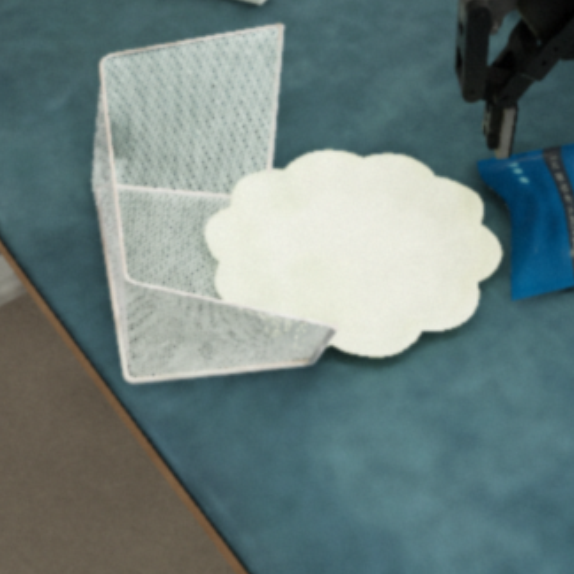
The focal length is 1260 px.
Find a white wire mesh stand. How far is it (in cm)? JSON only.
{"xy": [117, 302], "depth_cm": 75.1}
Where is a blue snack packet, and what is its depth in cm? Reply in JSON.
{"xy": [553, 218], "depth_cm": 74.8}
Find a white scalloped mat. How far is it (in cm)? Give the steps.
Location: (332, 263)
Endpoints: (234, 190), (478, 302)
Size in the image = sqrt((478 - 234)^2 + (302 - 190)^2) = 268 px
Real size ≈ 16.9 cm
Distance = focal length * real size / size in the image = 1260 * 16.9 / 268 = 79.5 cm
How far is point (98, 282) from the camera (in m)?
0.77
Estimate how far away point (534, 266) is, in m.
0.74
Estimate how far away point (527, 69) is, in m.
0.65
